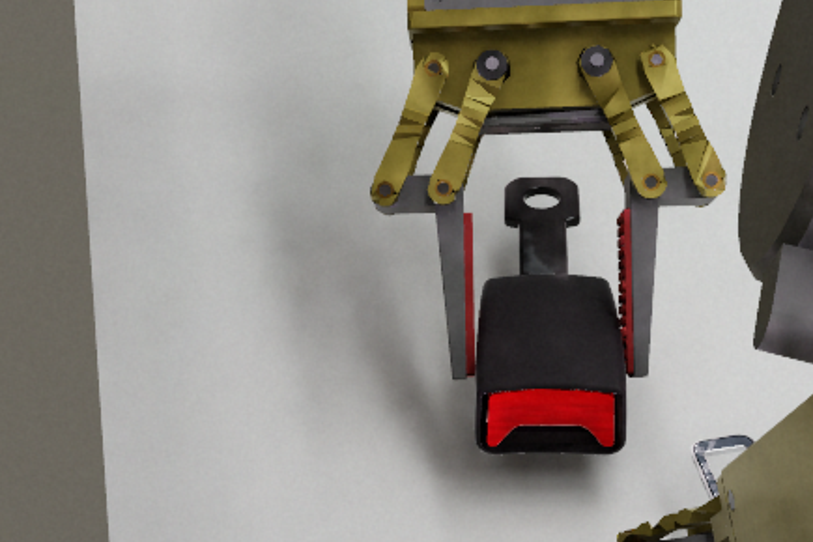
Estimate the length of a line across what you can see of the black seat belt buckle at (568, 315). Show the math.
Actual size ≈ 4.7 cm
Endpoints: (478, 315), (618, 315)
Size in the image = 618 - 478 = 140 px
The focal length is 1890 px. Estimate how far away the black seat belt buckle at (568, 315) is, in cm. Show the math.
Depth = focal length · actual size / size in the image = 1890 · 4.7 / 140 = 63.5 cm
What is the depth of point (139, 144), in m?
0.845
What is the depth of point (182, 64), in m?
0.891
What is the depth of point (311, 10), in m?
0.915
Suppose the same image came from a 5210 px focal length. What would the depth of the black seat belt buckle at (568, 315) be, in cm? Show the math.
Depth = focal length · actual size / size in the image = 5210 · 4.7 / 140 = 174.9 cm
